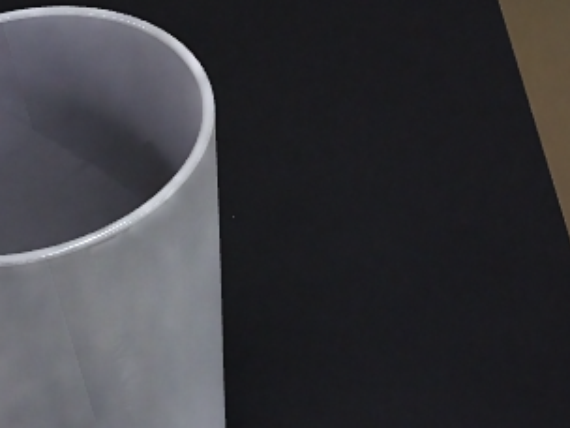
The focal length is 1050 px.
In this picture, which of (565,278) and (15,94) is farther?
(565,278)

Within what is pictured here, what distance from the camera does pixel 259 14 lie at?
0.466 m

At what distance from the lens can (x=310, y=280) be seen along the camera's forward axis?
0.355m

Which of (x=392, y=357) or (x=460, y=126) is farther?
(x=460, y=126)

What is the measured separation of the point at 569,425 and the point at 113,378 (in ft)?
0.488

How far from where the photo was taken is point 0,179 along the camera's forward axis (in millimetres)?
277

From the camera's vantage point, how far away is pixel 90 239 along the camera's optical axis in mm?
197

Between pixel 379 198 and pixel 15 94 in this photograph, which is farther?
pixel 379 198

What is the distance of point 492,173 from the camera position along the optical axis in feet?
1.274

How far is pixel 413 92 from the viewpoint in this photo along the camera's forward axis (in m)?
0.423

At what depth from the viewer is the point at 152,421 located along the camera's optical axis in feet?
0.816

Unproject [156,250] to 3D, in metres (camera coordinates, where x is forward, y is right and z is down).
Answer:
(0.211, -0.026, 0.007)

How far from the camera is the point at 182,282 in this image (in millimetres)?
225

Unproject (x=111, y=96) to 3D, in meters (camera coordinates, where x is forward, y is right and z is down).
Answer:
(0.265, -0.044, -0.030)

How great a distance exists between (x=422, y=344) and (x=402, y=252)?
4.0cm

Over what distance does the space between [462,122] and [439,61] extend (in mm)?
39

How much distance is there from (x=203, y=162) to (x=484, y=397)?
14.5cm
